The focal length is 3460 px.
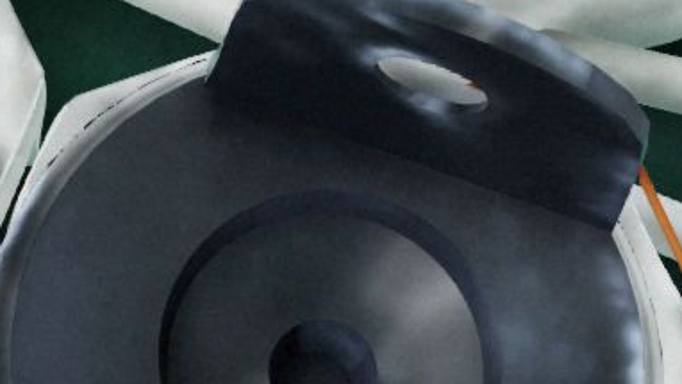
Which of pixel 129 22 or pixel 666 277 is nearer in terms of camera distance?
pixel 666 277

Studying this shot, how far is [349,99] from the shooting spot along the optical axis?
0.547 meters

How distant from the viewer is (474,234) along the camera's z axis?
563mm

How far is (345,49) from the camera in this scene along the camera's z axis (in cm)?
52.9

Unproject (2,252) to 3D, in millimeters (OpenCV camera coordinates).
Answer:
(-55, 10, 563)

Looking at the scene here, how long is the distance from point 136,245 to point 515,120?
0.067 m

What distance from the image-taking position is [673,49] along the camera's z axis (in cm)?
65.3

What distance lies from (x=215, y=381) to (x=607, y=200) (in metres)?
0.070

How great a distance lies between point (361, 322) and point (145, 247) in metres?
0.039

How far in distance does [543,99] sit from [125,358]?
82 mm

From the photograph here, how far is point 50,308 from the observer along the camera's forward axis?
551 mm

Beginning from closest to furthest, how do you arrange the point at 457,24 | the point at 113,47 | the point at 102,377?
the point at 457,24, the point at 102,377, the point at 113,47

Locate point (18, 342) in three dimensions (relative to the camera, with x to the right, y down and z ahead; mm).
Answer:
(-51, 24, 549)

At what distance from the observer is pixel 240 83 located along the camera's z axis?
55.6 cm

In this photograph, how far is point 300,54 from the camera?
0.536 metres

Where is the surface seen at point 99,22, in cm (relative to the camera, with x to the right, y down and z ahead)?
(-4.5, -3.1, 64.0)

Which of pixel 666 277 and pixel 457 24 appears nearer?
pixel 457 24

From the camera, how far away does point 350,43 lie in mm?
526

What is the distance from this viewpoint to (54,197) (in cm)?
55.7

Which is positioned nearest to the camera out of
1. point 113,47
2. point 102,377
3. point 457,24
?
point 457,24

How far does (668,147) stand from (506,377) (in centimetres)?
10.4

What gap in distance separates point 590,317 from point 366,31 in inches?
2.85

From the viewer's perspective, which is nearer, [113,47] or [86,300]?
[86,300]
